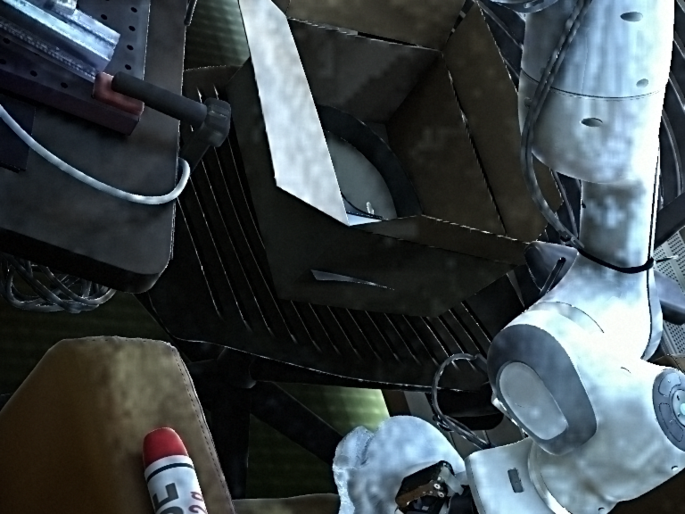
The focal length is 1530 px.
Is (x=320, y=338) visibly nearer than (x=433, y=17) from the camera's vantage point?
Yes

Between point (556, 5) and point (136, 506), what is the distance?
18.22 inches

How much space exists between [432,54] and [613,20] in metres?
0.752

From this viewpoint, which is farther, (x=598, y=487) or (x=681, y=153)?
(x=681, y=153)

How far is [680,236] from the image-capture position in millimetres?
1836

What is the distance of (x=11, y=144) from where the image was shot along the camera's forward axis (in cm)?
115.3

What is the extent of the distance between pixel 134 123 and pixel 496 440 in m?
0.831

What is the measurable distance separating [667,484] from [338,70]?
62.5 cm

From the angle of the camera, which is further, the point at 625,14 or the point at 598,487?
the point at 598,487

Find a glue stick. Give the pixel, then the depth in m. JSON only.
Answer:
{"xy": [167, 485], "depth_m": 1.062}

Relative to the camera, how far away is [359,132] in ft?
6.025

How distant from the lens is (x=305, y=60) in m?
1.776

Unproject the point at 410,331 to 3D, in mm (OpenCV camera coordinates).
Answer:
(77, 84, 1720)

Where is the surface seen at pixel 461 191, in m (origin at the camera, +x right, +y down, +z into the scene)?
(0.136, -0.075, 1.738)

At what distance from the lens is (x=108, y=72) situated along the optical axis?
1237 millimetres

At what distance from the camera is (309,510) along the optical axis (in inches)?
59.36

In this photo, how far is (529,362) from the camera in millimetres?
1226

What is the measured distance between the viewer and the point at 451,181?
5.764ft
